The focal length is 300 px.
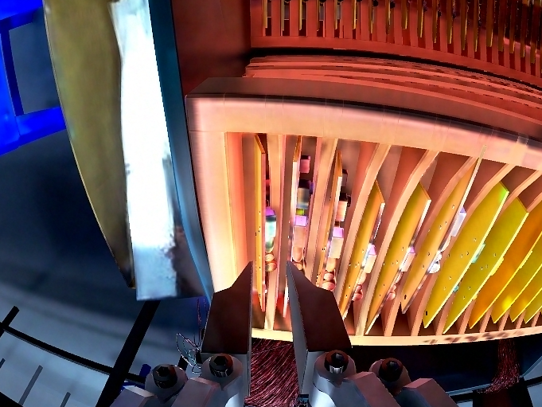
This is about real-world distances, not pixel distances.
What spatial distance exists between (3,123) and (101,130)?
0.20 metres

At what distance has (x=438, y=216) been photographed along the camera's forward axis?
0.13 meters

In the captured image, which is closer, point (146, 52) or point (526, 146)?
point (526, 146)

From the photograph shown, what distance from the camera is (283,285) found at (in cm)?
18.3

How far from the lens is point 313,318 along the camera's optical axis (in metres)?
0.08

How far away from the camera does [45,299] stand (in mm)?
1402

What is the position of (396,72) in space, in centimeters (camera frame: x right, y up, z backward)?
(10.9, 11.3, -22.7)

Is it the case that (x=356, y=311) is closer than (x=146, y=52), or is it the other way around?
(x=356, y=311)

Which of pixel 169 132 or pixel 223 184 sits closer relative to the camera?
pixel 223 184

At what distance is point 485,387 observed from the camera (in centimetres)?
28.2

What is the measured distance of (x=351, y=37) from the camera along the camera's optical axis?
0.26 m

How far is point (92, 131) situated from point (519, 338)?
774 mm

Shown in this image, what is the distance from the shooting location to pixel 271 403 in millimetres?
282

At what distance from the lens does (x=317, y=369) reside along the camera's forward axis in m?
0.06

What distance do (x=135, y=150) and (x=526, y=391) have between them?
55.78 inches

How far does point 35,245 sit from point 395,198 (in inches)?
62.65

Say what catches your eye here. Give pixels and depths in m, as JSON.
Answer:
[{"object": "circuit board", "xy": [263, 264], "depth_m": 0.146}]

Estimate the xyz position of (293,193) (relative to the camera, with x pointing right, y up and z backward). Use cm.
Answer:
(0.8, 0.4, -11.3)
